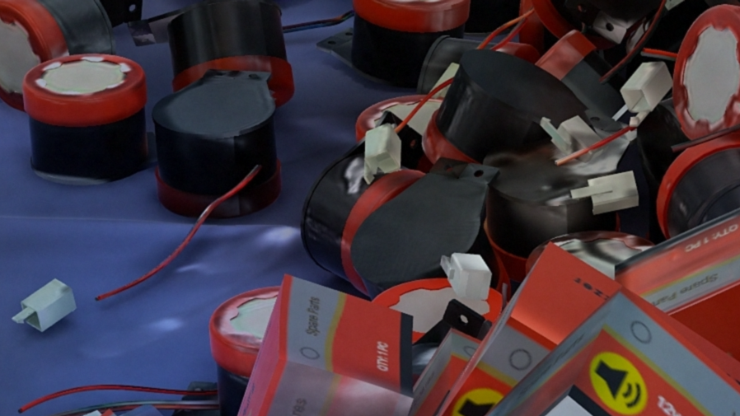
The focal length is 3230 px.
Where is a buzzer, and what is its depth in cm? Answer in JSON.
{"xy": [105, 127], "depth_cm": 134.9}
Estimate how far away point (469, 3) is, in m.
1.431
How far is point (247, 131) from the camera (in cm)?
131.1
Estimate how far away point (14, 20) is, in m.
1.410
